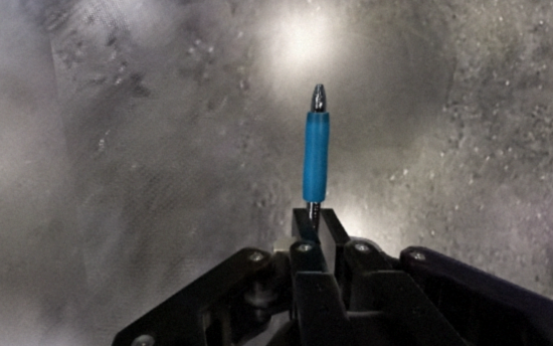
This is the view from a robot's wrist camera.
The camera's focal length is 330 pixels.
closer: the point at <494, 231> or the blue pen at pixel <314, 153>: blue pen at pixel <314, 153>
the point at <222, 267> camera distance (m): 0.11
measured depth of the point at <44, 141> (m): 0.23
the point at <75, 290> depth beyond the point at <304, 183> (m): 0.08
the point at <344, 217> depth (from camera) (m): 0.26
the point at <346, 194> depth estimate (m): 0.26
